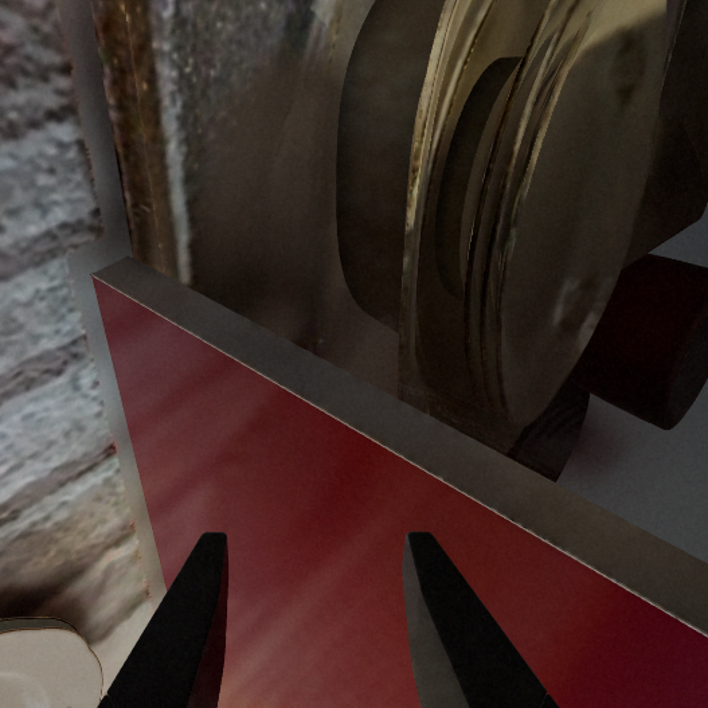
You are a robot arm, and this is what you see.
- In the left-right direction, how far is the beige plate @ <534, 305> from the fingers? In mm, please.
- Probably 120 millimetres to the right.
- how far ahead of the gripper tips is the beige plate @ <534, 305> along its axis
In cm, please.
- Close to 22.8 centimetres.
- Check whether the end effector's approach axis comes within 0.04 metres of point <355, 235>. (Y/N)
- N
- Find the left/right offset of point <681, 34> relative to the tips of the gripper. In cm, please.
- 21.9 centimetres to the right, roughly.
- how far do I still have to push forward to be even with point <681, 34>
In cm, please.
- 35.2 centimetres in the pointing direction.
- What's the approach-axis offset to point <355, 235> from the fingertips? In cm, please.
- Close to 22.6 centimetres.
